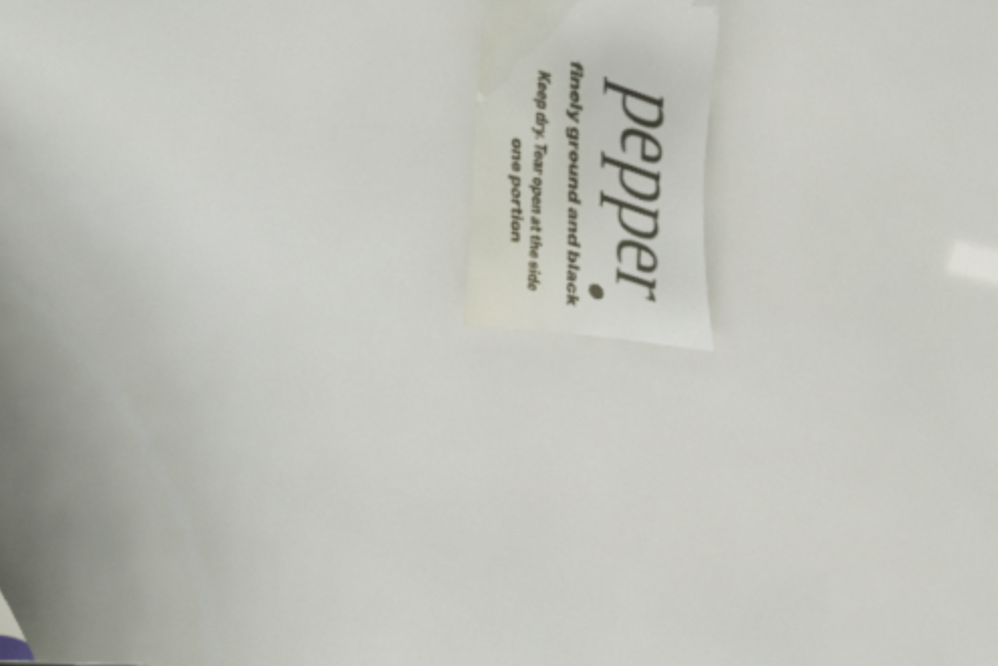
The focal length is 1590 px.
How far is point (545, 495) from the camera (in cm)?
18.2
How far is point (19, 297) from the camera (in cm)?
17.7
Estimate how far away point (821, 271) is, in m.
0.177
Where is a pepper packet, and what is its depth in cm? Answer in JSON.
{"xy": [593, 91], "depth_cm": 17.2}
